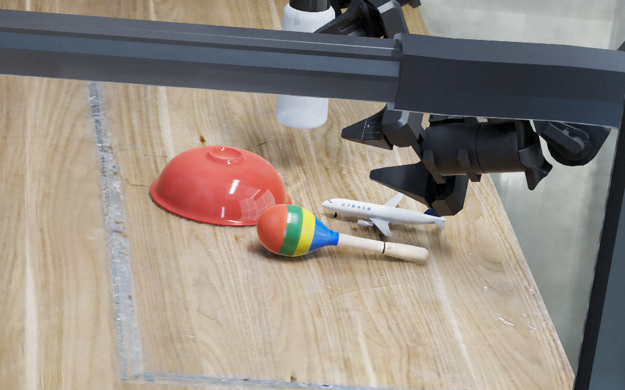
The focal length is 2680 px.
Query: Can you tell how far the colorful maraca at 287,238 is from the camera? Round it. Write numbers in words.
Result: Two hundred ninety-five centimetres.
Query: Can you tell how far the red bowl at 206,184 is from the camera? Round it. Write numbers in words.
Result: Three hundred four centimetres.
Query: Can you tell how far point 420,262 is from the camera? Round it. Write numbers in words.
Result: Three hundred one centimetres.
Query: Can you tell how far the white toy airplane at 365,209 is from the camera? Round it. Write numbers in words.
Result: Three hundred eight centimetres.
Query: Can you tell how far point 349,288 is from the camera? Round it. Write numbers in words.
Result: Two hundred ninety-two centimetres.
Query: Can you tell how far point 310,295 is from the camera? Round it. Write numbers in words.
Result: Two hundred eighty-nine centimetres.
Query: What is the depth value of point 208,357? Round it. Write numbers in words.
Result: Two hundred seventy-two centimetres.
